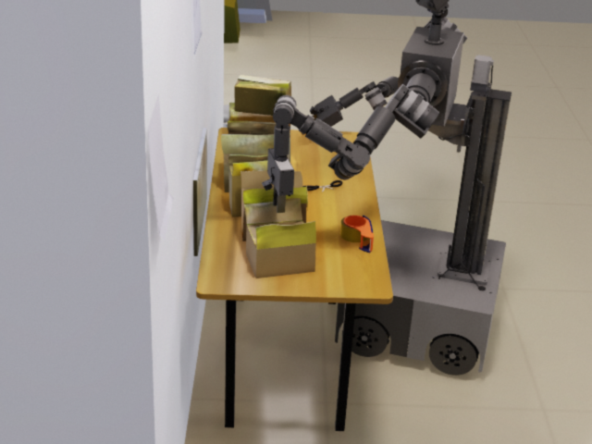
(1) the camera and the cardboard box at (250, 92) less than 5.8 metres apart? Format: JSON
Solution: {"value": true}
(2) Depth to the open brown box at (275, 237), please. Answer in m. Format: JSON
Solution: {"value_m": 2.99}
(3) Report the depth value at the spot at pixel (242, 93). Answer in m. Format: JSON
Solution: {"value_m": 3.70}
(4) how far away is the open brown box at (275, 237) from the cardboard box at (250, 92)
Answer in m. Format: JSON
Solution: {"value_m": 0.89}
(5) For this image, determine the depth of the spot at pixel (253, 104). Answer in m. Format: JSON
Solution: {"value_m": 3.72}
